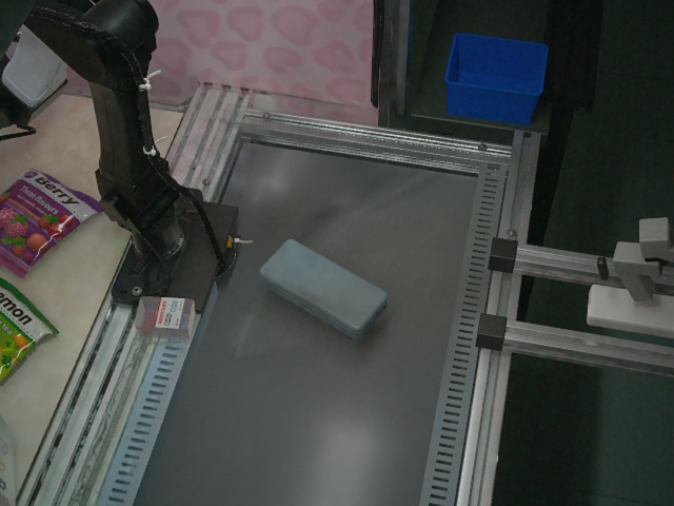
- If you measured straight from the surface at (x=298, y=61) to the grey case at (x=300, y=284) with a ruler, what would you get? Reply in plain English.
- roughly 0.38 m
- What's the as-the-crow-flies distance from the surface at (x=536, y=55) to the surface at (x=16, y=265)? Reply in plain English.
- Roughly 0.83 m.
- Which one's further back, the surface at (x=536, y=55) or the grey case at (x=300, y=284)? Reply in plain English.
- The surface at (x=536, y=55) is deeper.
- Which is nearer to the camera, would you say: the surface at (x=140, y=285) or the surface at (x=601, y=133)? Reply in plain English.
- the surface at (x=140, y=285)
- What depth would a depth sensor at the camera report for the surface at (x=219, y=263)? Reply in plain English.
- Approximately 1.38 m.
- What's the z-distance of the surface at (x=297, y=21) from the camera? Reply in plain English.
- It's roughly 1.46 m from the lens.
- What's the camera depth reading for the surface at (x=16, y=265)? Reply in plain English.
- Approximately 1.38 m.
